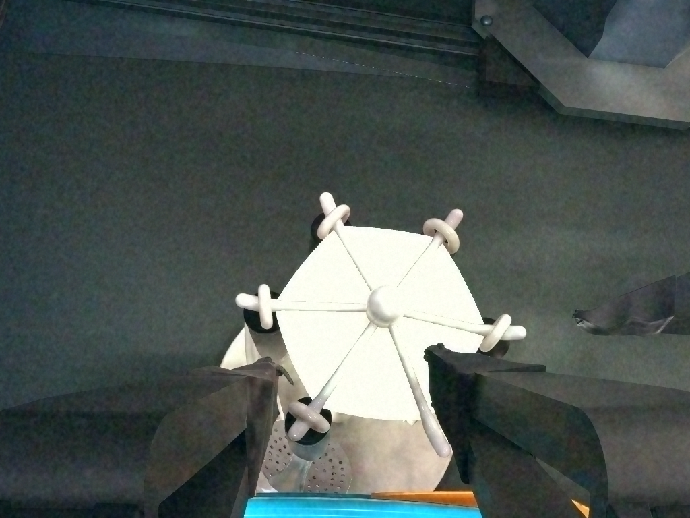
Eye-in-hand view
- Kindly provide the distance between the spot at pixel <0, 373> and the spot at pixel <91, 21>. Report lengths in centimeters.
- 24.7 centimeters
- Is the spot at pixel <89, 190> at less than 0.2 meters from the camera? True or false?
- false
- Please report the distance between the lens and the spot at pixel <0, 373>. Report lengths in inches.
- 14.5 inches
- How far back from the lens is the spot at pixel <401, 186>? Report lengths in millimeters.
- 429 millimeters
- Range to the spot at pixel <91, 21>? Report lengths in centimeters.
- 45.6 centimeters
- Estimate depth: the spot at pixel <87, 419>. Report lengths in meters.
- 0.076 meters
